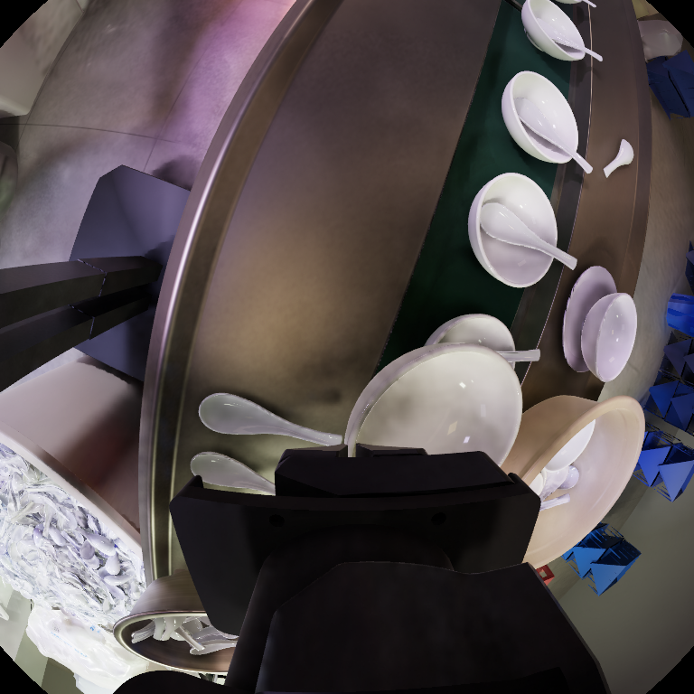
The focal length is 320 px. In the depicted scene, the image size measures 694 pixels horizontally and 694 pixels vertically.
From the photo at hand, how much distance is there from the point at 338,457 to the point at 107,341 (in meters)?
1.04

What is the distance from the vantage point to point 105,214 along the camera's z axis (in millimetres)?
697

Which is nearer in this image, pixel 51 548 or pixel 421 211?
pixel 421 211

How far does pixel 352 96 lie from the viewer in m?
0.21

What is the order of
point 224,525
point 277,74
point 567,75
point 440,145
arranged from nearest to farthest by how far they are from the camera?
point 224,525 → point 277,74 → point 440,145 → point 567,75

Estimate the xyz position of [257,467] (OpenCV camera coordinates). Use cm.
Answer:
(-8.7, 11.6, 28.1)

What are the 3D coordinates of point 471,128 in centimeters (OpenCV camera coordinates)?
(13.8, -24.2, 27.2)

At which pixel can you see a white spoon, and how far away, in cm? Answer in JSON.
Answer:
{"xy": [225, 406], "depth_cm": 25.4}

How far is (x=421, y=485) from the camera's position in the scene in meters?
0.08

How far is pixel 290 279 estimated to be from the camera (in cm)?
24.1

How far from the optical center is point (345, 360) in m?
0.27

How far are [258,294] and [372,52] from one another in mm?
245

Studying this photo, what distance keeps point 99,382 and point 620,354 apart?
1.25 m

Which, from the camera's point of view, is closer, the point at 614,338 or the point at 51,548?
the point at 614,338

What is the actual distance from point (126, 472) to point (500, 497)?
0.84 m

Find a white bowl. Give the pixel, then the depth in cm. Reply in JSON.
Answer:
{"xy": [610, 344], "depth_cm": 33.8}

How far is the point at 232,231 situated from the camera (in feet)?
0.72

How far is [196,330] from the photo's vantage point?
234 millimetres

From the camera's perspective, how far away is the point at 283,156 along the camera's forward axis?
0.21m
